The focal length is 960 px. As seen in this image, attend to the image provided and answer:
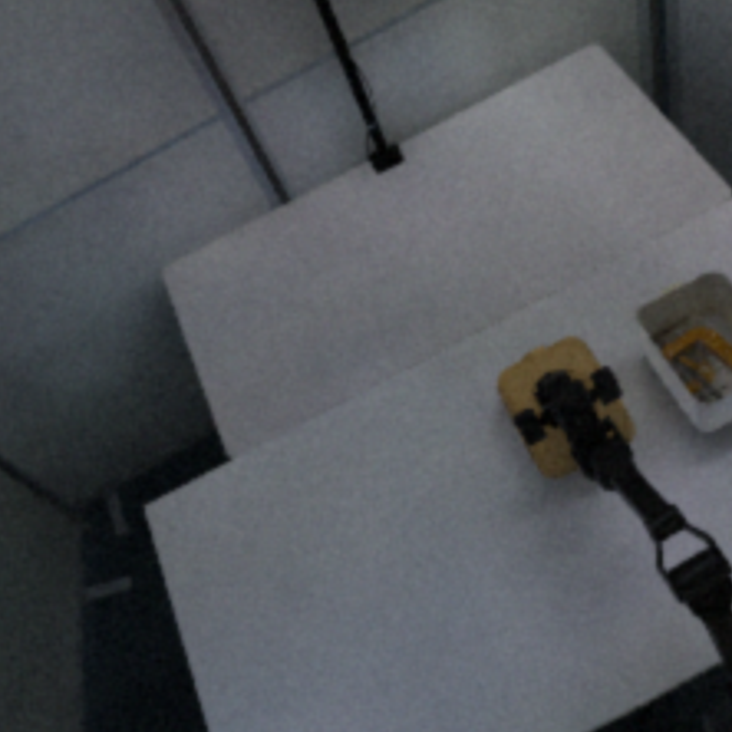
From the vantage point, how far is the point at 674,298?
1.763m

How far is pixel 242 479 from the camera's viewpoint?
1.982 metres

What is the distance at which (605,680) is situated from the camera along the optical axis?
156.6cm

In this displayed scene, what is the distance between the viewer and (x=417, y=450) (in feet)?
6.212

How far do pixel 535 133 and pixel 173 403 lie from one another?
49.55 inches

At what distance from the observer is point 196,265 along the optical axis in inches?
92.11

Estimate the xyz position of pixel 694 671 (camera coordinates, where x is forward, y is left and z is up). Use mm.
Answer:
(1531, -537, -498)

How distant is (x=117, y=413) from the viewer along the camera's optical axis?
2695 mm

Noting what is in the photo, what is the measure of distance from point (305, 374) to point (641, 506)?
0.917 meters

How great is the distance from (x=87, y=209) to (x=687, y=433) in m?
1.357

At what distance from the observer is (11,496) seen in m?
2.595

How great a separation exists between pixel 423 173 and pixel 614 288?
577 millimetres

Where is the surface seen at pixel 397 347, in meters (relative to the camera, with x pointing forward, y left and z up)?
(2.033, -0.070, 0.037)

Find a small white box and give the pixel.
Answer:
(680,301)

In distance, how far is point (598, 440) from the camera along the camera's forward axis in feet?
4.972

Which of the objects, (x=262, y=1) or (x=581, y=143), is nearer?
(x=262, y=1)
